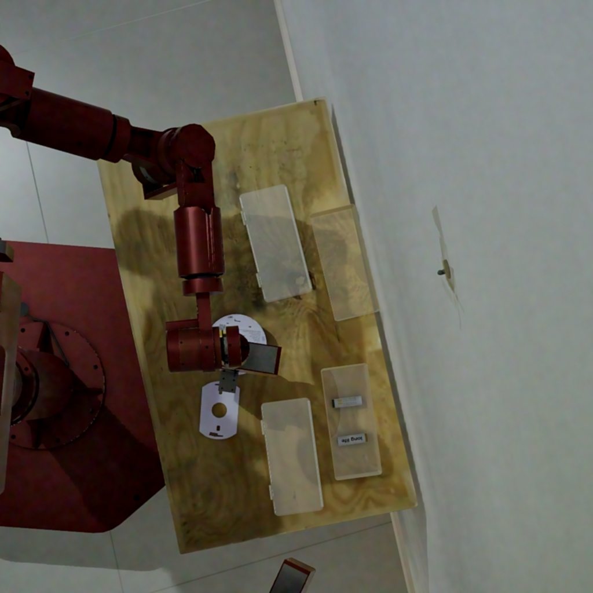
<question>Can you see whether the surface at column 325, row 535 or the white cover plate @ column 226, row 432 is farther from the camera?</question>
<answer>surface at column 325, row 535</answer>
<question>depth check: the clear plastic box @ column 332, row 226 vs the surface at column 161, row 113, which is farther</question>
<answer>surface at column 161, row 113</answer>
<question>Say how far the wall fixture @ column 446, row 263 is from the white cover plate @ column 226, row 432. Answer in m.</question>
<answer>0.87</answer>
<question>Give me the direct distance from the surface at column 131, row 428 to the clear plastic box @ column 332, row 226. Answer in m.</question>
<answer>0.70</answer>
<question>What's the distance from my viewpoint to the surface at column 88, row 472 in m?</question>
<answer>2.67</answer>
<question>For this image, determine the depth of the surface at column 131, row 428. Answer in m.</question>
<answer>2.68</answer>
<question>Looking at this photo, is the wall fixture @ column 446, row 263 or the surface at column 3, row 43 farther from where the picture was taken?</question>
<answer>surface at column 3, row 43</answer>
